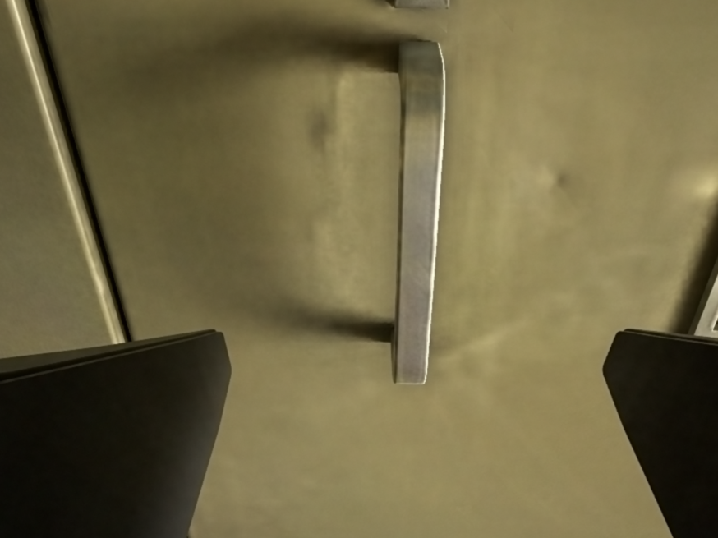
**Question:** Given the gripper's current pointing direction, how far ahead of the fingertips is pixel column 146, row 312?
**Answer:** 6.1cm from the fingertips.

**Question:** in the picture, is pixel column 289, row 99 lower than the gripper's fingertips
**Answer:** No.

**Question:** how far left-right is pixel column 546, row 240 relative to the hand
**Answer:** Close to 4.3cm right.

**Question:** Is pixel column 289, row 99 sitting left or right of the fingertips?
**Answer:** My answer: left.

